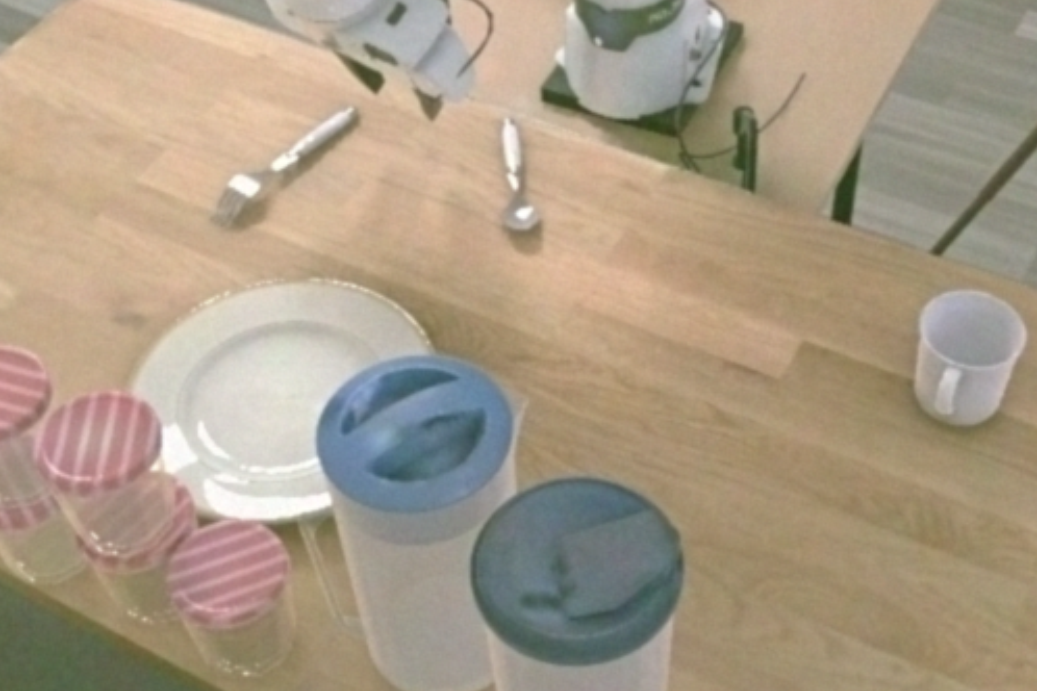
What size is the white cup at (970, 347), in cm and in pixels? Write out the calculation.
Actual size ≈ 10.8 cm
Opposite edges: (966, 424), (974, 291)
Size in pixels = √((974 − 966)² + (424 − 291)²) = 133 px
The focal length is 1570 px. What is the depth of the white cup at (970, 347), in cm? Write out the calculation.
Depth = focal length × actual size ÷ size in pixels = 1570 × 10.8 ÷ 133 = 127.5 cm
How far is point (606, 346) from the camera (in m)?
1.352
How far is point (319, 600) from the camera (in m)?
1.179
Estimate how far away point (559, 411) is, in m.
1.303
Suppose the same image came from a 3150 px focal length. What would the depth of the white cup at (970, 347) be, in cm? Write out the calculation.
Depth = focal length × actual size ÷ size in pixels = 3150 × 10.8 ÷ 133 = 255.8 cm
